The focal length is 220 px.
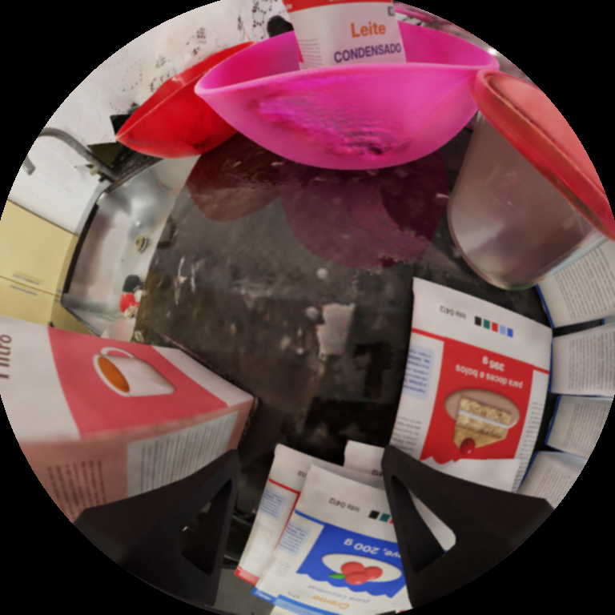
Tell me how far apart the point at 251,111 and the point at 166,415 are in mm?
131

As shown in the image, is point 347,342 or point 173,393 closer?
point 173,393

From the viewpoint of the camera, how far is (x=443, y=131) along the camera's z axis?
72 mm

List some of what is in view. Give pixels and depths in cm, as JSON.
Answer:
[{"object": "magenta mixing bowl", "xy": [325, 108], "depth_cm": 6.2}]

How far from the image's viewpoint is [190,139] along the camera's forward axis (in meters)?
0.155

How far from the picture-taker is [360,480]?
0.084 metres

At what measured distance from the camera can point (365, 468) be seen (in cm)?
8.7

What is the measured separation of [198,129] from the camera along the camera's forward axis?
0.481ft

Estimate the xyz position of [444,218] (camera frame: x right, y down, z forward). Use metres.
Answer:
(0.088, -0.057, 0.115)

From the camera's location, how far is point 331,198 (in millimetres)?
138

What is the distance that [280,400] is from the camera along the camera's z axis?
118 mm

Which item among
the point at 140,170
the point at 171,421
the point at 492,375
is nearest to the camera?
the point at 171,421

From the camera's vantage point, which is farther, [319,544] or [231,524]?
[231,524]

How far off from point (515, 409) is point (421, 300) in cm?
8.7

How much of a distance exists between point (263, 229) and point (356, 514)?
0.597 ft

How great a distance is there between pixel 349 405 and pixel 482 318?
0.087 m

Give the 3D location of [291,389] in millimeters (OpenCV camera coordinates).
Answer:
(-9, 46, 118)

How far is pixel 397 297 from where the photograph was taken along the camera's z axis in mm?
114
